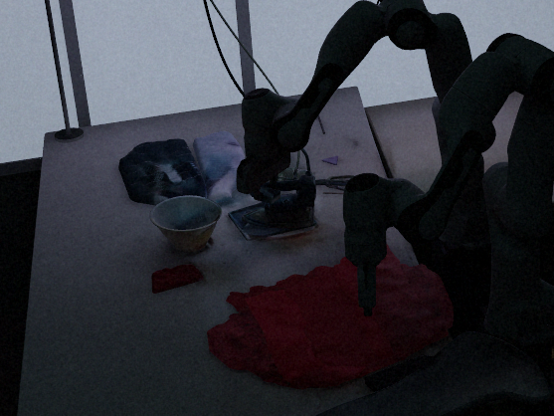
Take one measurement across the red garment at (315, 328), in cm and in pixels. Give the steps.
Real span ≈ 61.9 cm
Endpoints: (217, 359), (445, 289)
Apparent span = sqrt((445 - 217)^2 + (359 - 289)^2) = 239 px
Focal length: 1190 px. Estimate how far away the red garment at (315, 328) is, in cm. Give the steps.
Depth = focal length * real span / apparent span = 1190 * 61.9 / 239 = 308.2 cm
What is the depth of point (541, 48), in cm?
247.4
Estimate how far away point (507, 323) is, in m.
2.77
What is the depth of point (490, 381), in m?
2.48
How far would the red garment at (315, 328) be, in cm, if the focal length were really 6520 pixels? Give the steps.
Depth = focal length * real span / apparent span = 6520 * 61.9 / 239 = 1688.7 cm
